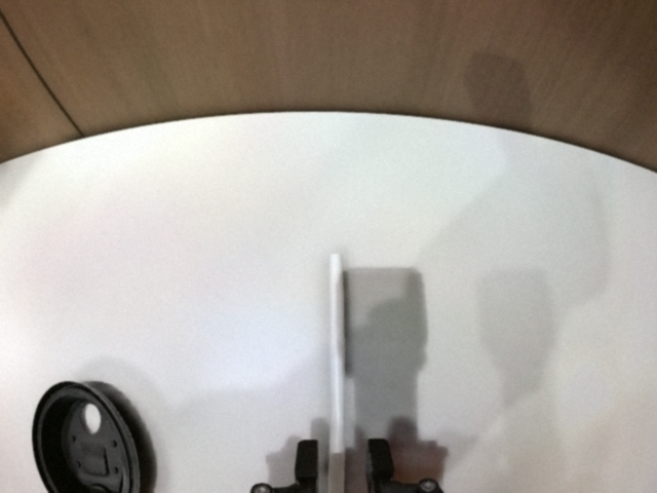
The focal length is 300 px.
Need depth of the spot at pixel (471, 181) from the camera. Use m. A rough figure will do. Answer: 0.19 metres.
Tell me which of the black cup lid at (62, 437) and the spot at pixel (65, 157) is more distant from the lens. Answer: The spot at pixel (65, 157).
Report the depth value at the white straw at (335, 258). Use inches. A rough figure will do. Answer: 6 inches.
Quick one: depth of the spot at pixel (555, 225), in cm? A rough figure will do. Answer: 18 centimetres.
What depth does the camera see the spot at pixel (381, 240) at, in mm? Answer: 175 millimetres.
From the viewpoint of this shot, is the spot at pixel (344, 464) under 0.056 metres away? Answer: No.
